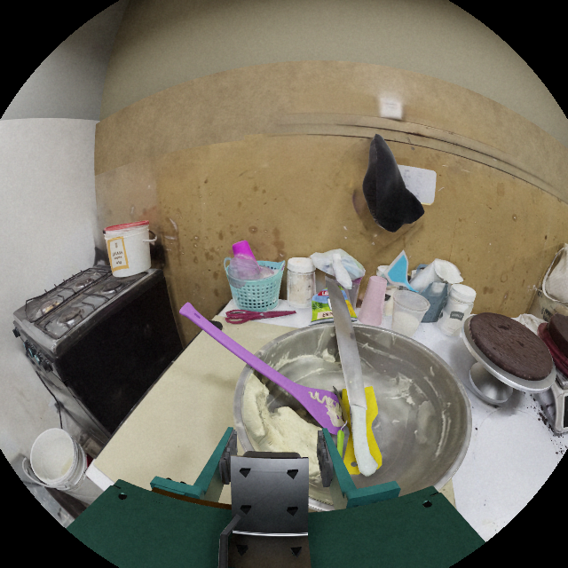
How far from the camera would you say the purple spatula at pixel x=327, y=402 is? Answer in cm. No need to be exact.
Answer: 35 centimetres
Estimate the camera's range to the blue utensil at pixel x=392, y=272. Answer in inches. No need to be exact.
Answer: 24 inches
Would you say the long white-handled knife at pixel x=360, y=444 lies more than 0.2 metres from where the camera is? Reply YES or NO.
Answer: YES
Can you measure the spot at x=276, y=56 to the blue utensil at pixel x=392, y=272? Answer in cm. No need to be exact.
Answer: 84 centimetres
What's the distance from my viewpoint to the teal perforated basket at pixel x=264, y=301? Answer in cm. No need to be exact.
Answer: 69 centimetres
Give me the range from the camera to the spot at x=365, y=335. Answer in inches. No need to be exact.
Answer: 17 inches
